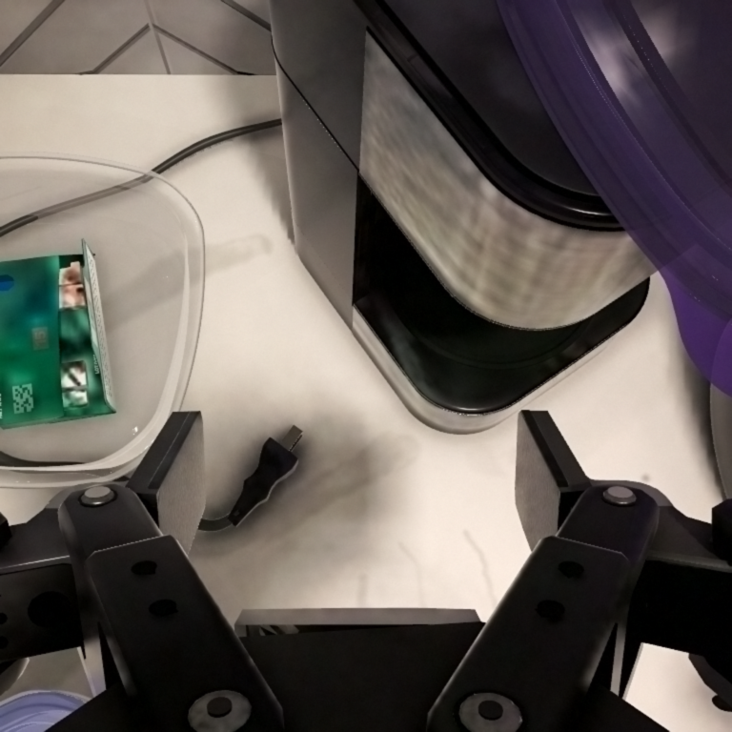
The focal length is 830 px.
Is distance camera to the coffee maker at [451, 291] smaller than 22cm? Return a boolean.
False
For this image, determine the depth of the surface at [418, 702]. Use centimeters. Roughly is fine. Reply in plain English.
The z-distance from the camera to the surface at [418, 702] is 9cm.
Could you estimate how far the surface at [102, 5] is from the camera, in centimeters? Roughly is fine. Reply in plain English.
From the lens, the surface at [102, 5] is about 45cm away.
